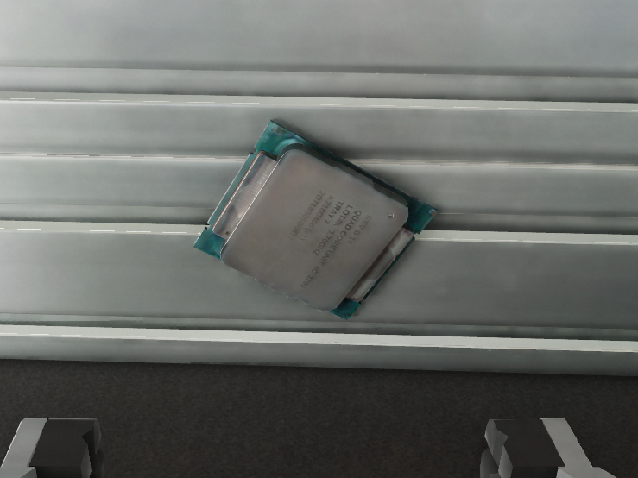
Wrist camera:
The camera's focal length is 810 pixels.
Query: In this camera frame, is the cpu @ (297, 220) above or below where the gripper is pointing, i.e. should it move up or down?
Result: up
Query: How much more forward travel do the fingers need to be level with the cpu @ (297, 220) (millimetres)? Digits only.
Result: 72
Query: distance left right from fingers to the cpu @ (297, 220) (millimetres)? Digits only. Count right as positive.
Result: 3
